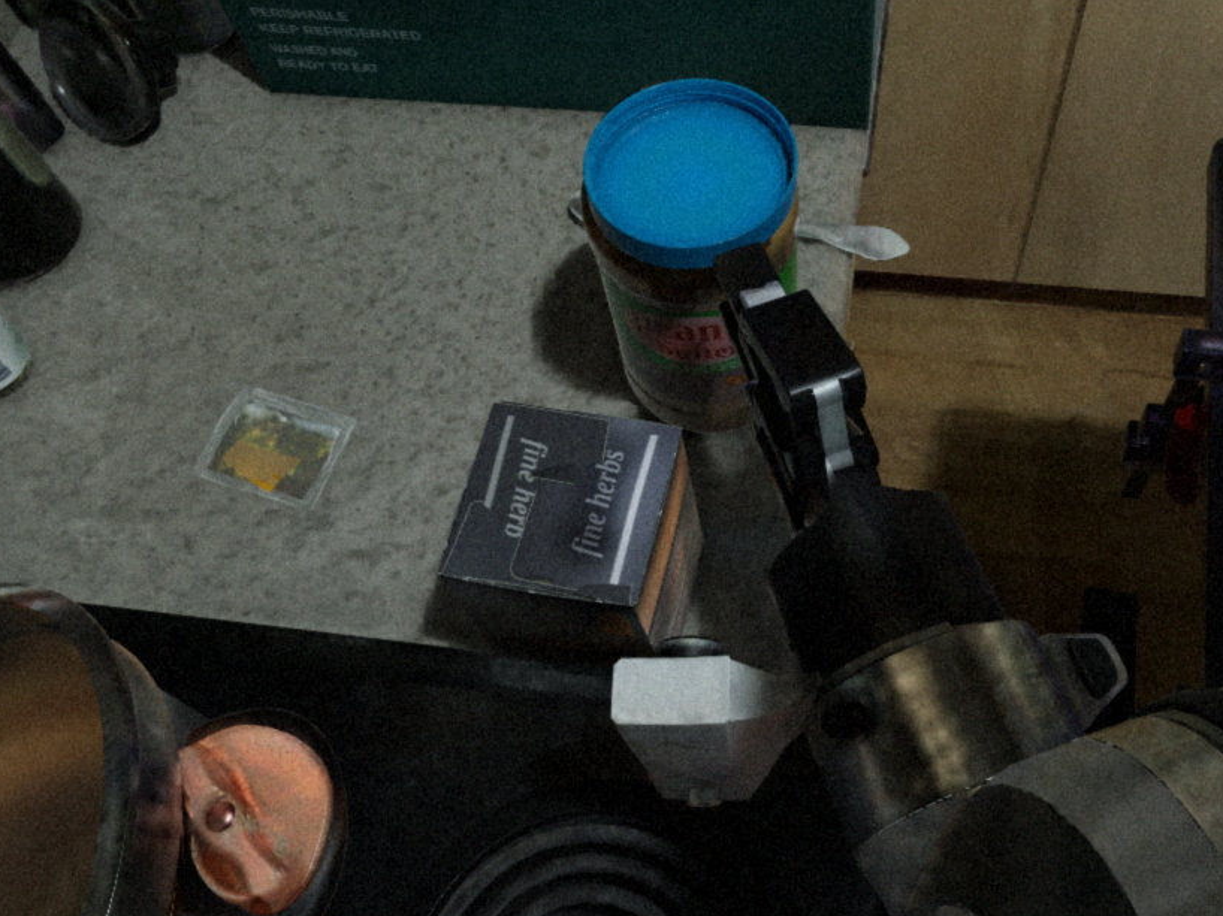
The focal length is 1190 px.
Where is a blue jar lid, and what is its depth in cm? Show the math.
Location: (709, 162)
Endpoints: (583, 174), (796, 174)
Size in the image = 796 - 583 = 213 px
True size ≈ 9.4 cm
Distance = focal length * true size / size in the image = 1190 * 9.4 / 213 = 52.5 cm
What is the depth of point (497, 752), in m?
0.55
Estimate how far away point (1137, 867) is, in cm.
25.8
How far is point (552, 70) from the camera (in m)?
0.76
